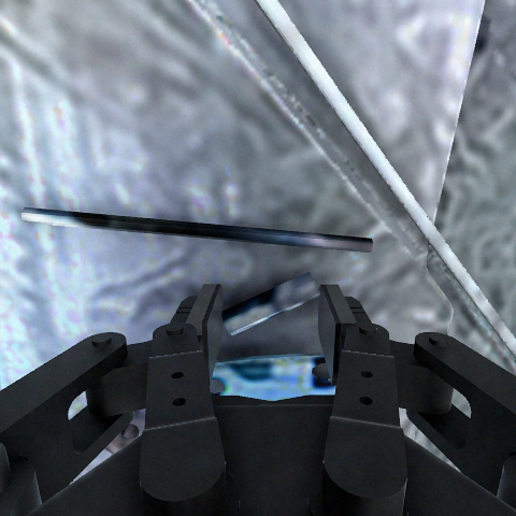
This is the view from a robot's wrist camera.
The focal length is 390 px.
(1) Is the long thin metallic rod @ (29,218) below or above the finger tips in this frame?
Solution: above
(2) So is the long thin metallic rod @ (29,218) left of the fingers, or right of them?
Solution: left
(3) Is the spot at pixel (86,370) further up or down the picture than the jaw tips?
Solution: down
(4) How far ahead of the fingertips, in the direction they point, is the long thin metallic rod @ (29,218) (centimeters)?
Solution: 0.6 centimeters
